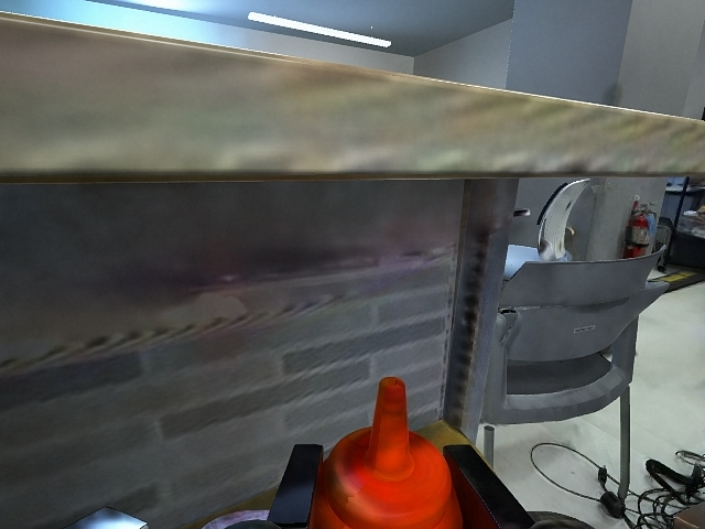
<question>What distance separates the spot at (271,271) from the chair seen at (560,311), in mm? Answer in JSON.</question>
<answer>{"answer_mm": 795}</answer>
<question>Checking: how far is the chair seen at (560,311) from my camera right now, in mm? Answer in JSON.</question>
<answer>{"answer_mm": 796}</answer>
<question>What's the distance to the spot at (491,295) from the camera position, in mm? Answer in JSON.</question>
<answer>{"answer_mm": 216}</answer>
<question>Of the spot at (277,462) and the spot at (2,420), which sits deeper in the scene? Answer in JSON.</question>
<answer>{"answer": "spot at (277,462)"}</answer>
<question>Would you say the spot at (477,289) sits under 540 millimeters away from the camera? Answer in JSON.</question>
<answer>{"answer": true}</answer>
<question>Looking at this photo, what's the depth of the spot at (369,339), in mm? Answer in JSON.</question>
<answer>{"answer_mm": 208}</answer>
